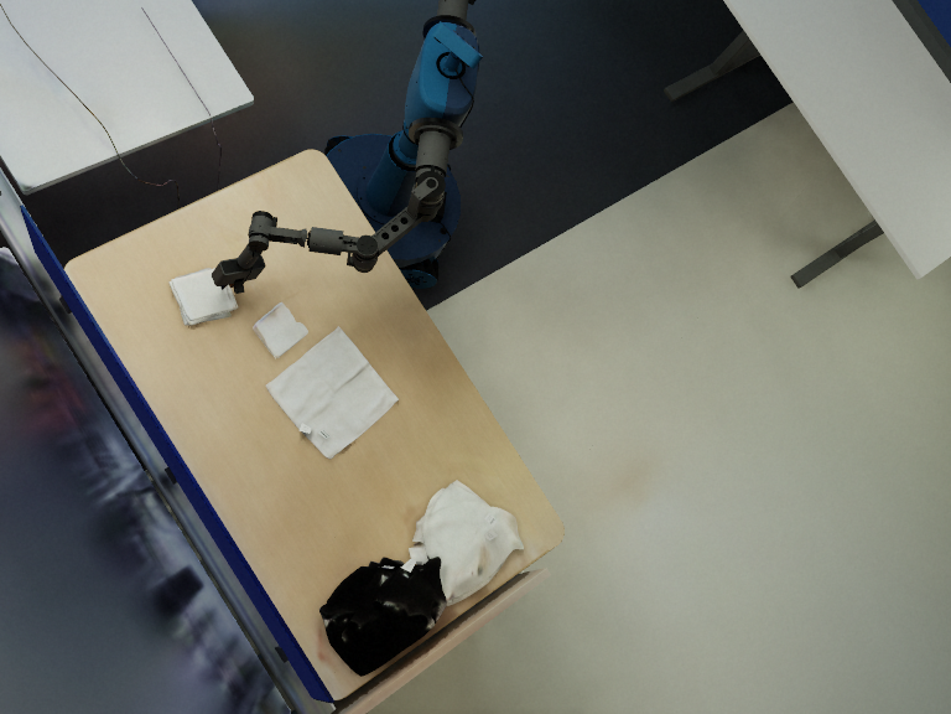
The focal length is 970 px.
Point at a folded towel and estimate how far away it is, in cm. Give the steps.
Pixel: (284, 325)
Opposite edges: (266, 313), (293, 346)
Apparent size = sqrt((293 - 266)**2 + (346 - 313)**2) = 43 px
True size ~ 13.1 cm
Distance = focal length * true size / apparent size = 970 * 13.1 / 43 = 295.5 cm
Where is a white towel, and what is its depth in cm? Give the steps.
Pixel: (336, 382)
Opposite edges: (302, 357), (364, 432)
Apparent size = sqrt((364 - 302)**2 + (432 - 357)**2) = 97 px
True size ~ 30.6 cm
Distance = focal length * true size / apparent size = 970 * 30.6 / 97 = 306.0 cm
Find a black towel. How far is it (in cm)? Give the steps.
Pixel: (401, 598)
Opposite edges: (390, 575), (428, 630)
Apparent size = sqrt((428 - 390)**2 + (630 - 575)**2) = 67 px
True size ~ 19.4 cm
Distance = focal length * true size / apparent size = 970 * 19.4 / 67 = 280.9 cm
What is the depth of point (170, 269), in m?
3.000
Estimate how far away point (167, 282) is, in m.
2.988
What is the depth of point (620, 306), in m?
4.240
